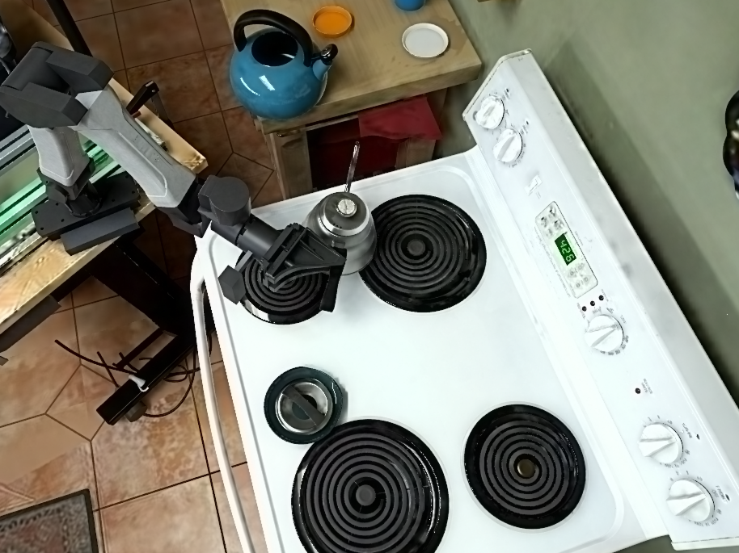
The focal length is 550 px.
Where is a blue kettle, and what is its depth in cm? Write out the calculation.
Position in the image: (267, 83)
Edges: (259, 116), (292, 20)
Size in the image = sqrt((292 - 259)**2 + (116 - 20)**2) = 102 px
True size ~ 19.5 cm
Distance = focal length * true size / size in the image = 550 * 19.5 / 102 = 105.1 cm
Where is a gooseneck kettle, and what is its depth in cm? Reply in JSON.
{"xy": [361, 254], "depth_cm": 94.2}
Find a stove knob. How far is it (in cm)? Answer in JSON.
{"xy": [703, 508], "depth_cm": 67.4}
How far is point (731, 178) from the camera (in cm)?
68.9
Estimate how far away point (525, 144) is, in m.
0.87
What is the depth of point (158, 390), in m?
1.84
